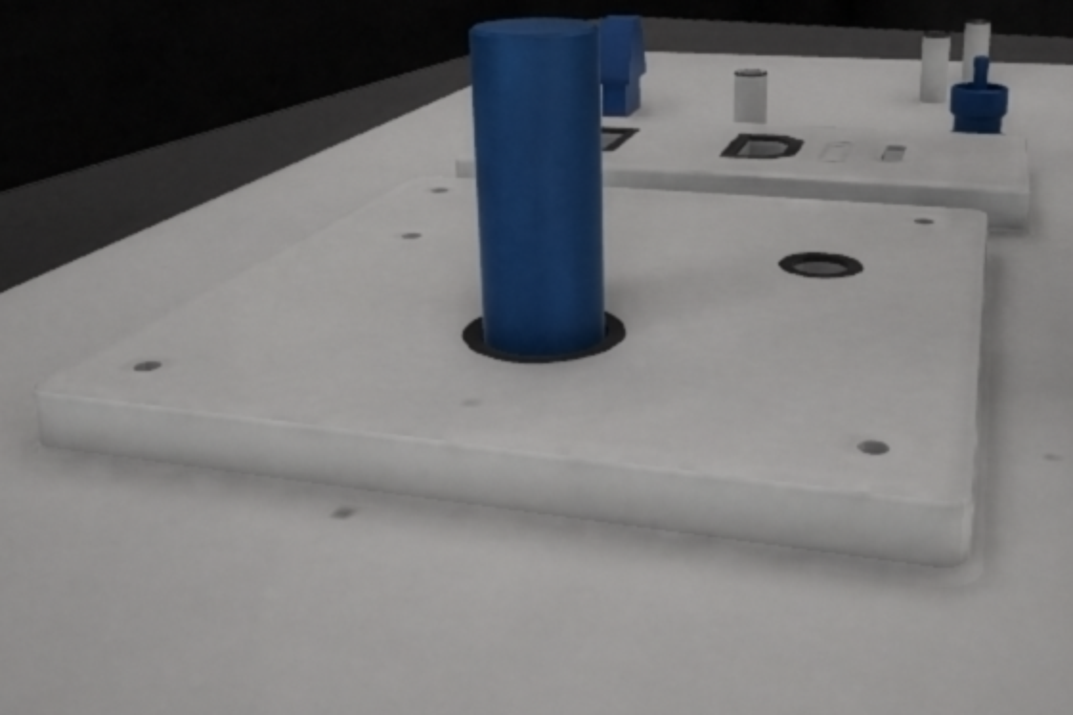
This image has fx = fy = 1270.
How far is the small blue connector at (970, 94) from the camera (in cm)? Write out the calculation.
Actual span ≈ 1.3 cm
Edge pixels: (950, 94), (1007, 94)
Span in pixels = 1007 - 950 = 57 px
Distance from the camera = focal length * actual span / span in pixels = 1270 * 1.3 / 57 = 29.0 cm
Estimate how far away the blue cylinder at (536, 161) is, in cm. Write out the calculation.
Actual span ≈ 4.2 cm
Edge pixels: (534, 17), (540, 355)
Span in pixels = sqrt((540 - 534)^2 + (355 - 17)^2) = 338 px
Distance from the camera = focal length * actual span / span in pixels = 1270 * 4.2 / 338 = 15.8 cm
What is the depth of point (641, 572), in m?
0.13
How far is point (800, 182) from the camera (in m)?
0.25
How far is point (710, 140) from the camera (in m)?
0.28
